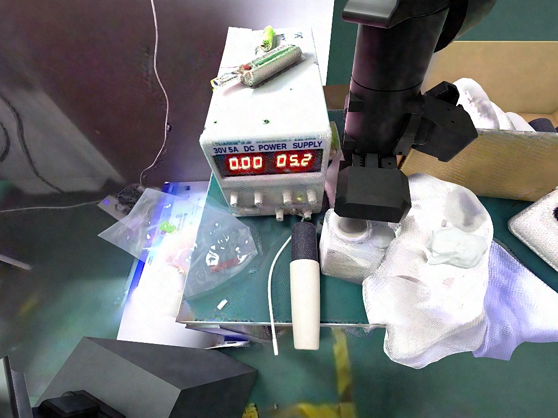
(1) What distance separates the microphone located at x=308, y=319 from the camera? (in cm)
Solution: 23.8
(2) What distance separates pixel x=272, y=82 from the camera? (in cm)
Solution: 26.3
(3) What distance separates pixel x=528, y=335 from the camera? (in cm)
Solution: 24.1
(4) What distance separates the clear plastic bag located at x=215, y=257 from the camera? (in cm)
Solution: 29.2
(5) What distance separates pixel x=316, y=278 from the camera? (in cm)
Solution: 26.2
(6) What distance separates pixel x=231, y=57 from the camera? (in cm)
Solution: 29.8
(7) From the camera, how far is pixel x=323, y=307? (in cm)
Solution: 27.1
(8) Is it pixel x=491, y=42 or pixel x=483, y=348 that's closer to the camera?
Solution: pixel x=483, y=348
